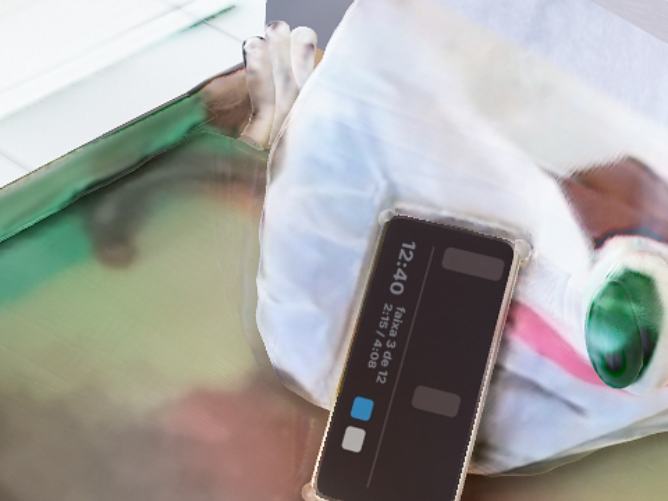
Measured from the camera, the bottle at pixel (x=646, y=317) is 0.890 m away.
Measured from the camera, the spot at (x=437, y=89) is 1.008 m away.
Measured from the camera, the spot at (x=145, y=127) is 1.245 m away.
